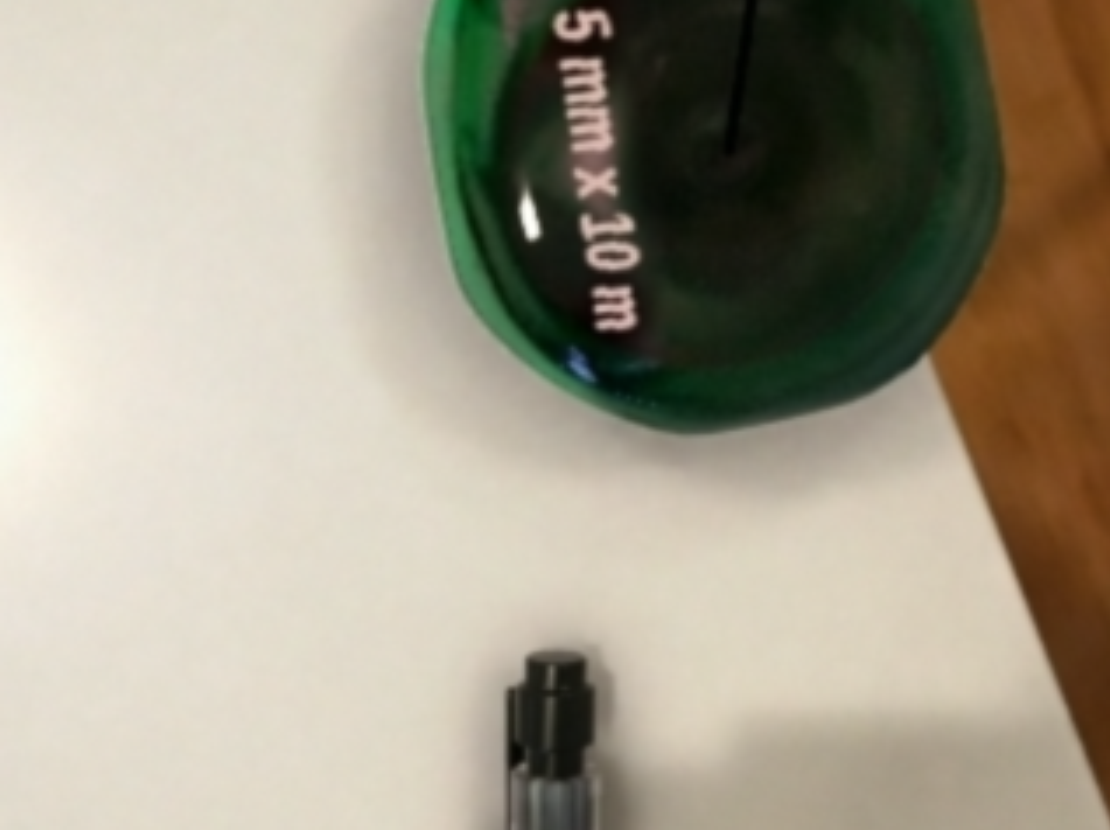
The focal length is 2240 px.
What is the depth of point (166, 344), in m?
0.221
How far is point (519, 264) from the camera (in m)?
0.203
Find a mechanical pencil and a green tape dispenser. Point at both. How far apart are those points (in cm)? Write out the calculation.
Mechanical pencil: at (558, 695), depth ≈ 22.2 cm
Green tape dispenser: at (702, 267), depth ≈ 20.2 cm
Gap across the image ≈ 4.1 cm
Depth gap = 22.2 − 20.2 = 2.0 cm
Distance = √(gap across the image² + depth gap²) = √(4.1² + 2.0²) = 4.6 cm
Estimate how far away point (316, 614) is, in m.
0.228
